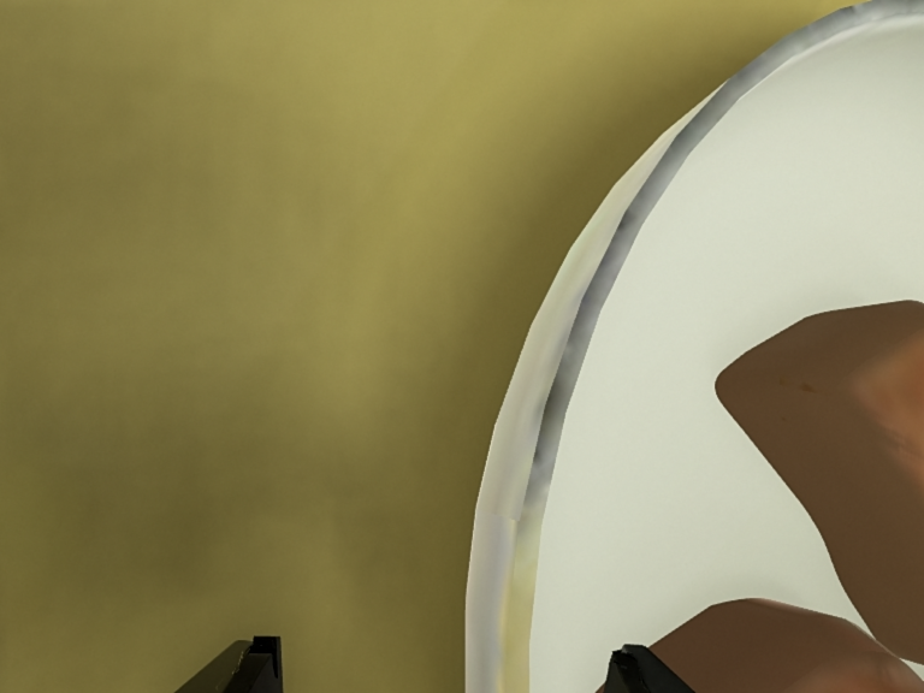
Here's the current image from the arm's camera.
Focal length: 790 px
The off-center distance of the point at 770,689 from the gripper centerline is 48 millimeters to the right.
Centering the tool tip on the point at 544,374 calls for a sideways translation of 12 millimeters to the right.
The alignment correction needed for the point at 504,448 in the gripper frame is 8 millimeters to the right and 22 millimeters up.
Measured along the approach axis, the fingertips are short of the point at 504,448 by 18 millimeters.
